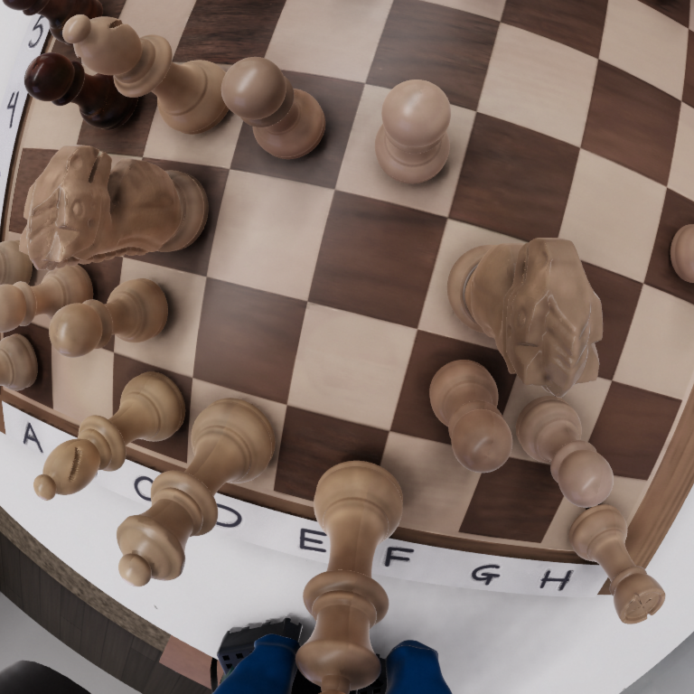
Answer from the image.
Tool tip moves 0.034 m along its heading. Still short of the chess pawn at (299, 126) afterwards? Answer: yes
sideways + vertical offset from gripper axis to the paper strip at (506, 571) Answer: The alignment correction needed for the paper strip at (506, 571) in the gripper's frame is 0.055 m to the right and 0.053 m down.
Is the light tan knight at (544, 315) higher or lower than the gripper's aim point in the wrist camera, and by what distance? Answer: Looks like 0.078 m up.
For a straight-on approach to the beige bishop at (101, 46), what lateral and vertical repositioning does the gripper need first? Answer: Needs 0.062 m to the left and 0.144 m up to point at the beige bishop at (101, 46).
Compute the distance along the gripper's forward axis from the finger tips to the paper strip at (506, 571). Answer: About 0.075 m along the axis.
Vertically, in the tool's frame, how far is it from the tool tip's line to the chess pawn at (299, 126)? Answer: Should be 0.126 m up.
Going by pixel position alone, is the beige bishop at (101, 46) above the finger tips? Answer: Yes.
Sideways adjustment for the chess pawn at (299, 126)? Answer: 0.023 m to the left or so.
